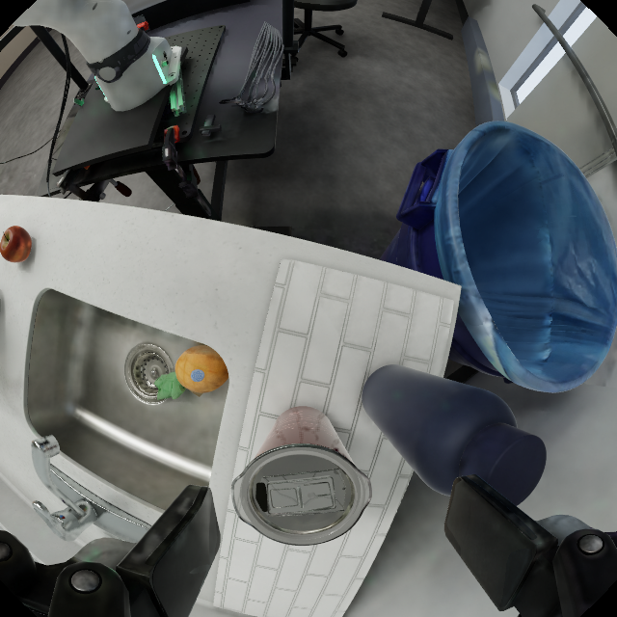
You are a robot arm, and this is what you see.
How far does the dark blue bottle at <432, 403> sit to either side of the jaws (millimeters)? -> 69 right
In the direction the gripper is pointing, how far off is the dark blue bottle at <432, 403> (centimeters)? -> 8.9
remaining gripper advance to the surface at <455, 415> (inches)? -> 2.6
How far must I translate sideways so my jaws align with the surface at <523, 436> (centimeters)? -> 9.3 right
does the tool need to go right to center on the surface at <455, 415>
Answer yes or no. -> yes
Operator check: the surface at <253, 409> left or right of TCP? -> left
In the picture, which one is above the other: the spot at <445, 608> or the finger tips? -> the finger tips
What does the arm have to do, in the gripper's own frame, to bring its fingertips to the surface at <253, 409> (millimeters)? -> 71 left; 40 down; 242 forward
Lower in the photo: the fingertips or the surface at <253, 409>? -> the fingertips
